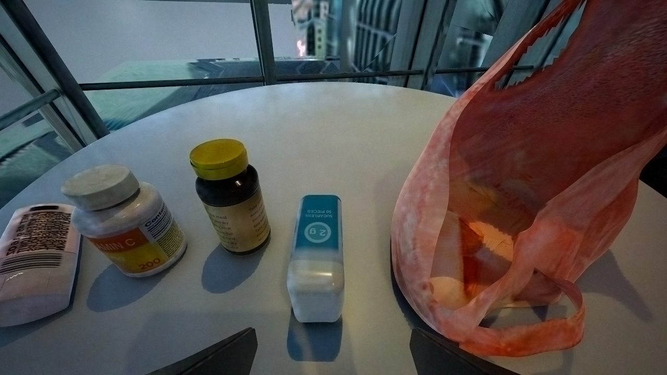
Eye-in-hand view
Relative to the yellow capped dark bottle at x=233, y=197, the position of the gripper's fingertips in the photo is lower.
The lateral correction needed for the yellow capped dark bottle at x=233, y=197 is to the left.
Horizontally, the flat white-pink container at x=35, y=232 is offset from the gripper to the left.
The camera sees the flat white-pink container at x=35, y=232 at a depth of 20 cm.
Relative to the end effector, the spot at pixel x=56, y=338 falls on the left.
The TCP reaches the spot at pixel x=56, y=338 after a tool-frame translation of 21 cm left, 7 cm down and 5 cm forward.
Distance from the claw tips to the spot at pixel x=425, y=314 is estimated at 10 cm.
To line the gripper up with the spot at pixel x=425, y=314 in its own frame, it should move 7 cm right and 5 cm down.
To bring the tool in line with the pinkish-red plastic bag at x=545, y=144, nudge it right.
